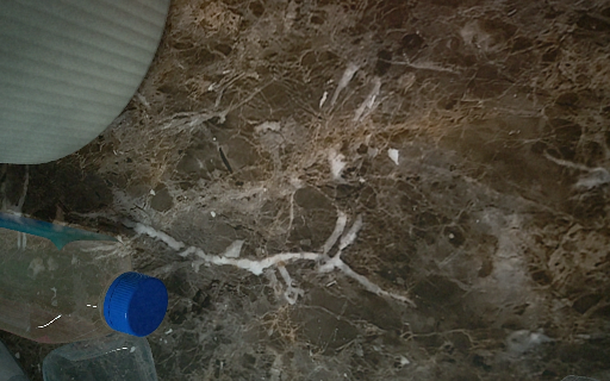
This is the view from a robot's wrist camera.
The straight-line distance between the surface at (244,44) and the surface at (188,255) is 0.121 metres.
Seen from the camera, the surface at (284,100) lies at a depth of 0.366 metres.
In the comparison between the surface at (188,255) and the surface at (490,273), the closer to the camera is the surface at (490,273).
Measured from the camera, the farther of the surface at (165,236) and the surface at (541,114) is the surface at (165,236).
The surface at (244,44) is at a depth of 0.382 metres.
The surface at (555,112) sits 0.297 metres from the camera.
